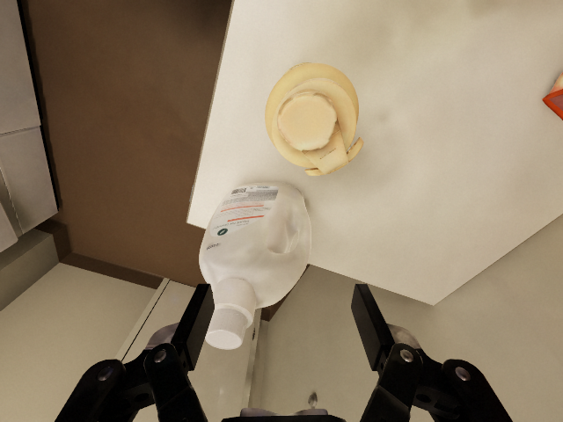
* **point-to-point distance pixel (138, 377)–the translucent plastic jug @ (256, 221):** 26.6 centimeters
* **measured depth of the translucent plastic jug @ (256, 221):** 34.8 centimeters
* **pixel (28, 69) compared to pixel (299, 270), nearer:** pixel (299, 270)
* **pixel (296, 199) distance from pixel (299, 270):** 16.7 centimeters
* **pixel (296, 199) range from camera:** 43.4 centimeters
* **d(pixel (267, 219), pixel (28, 69)):** 168.3 centimeters
* **pixel (339, 65) observed depth:** 34.9 centimeters
* **pixel (138, 377) depth value:** 8.8 centimeters
